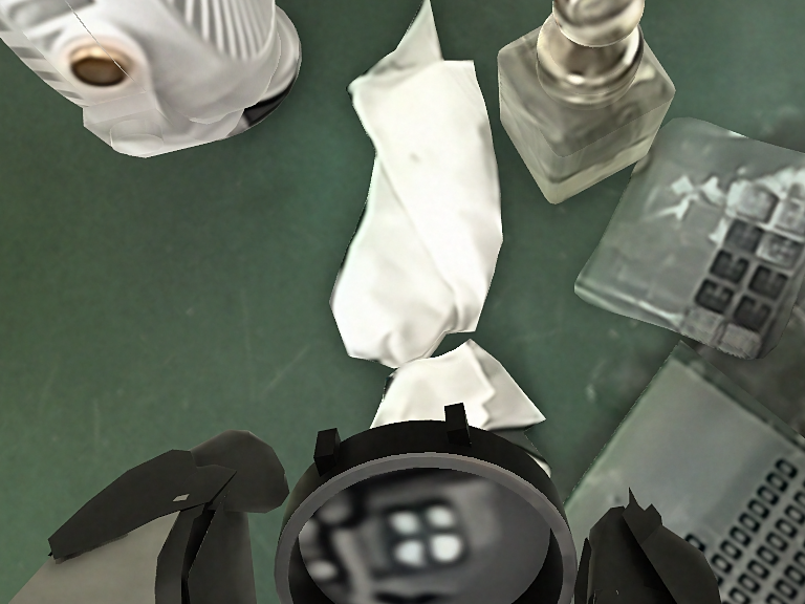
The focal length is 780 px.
<question>How far left/right, up/down and in/out from the fingertips is the clear glass bottle at (539, 135)?</question>
<answer>Right by 4.6 centimeters, up by 2.5 centimeters and forward by 18.7 centimeters</answer>
<question>How far left/right, up/down and in/out from the fingertips is the white cloth at (439, 159)?</question>
<answer>Right by 1.3 centimeters, up by 0.4 centimeters and forward by 23.7 centimeters</answer>
